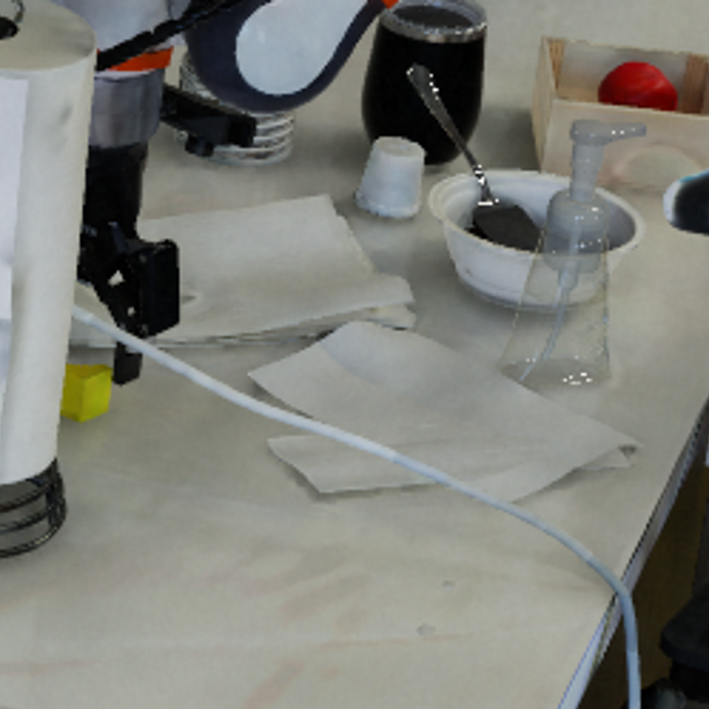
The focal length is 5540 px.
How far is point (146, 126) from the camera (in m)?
3.56
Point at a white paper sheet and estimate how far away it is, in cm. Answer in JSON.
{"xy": [334, 371], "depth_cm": 376.0}
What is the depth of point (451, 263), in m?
3.96
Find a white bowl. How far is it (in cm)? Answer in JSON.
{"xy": [457, 203], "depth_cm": 395.1}
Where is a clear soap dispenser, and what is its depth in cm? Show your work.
Location: (570, 286)
Edge pixels: (518, 302), (608, 319)
Span in pixels = √((608 - 518)² + (319 - 302)²) = 92 px
True span ≈ 6.3 cm
Depth = focal length · true span / span in pixels = 5540 · 6.3 / 92 = 379.4 cm
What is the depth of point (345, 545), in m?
3.53
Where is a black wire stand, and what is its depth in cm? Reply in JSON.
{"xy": [55, 485], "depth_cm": 352.6}
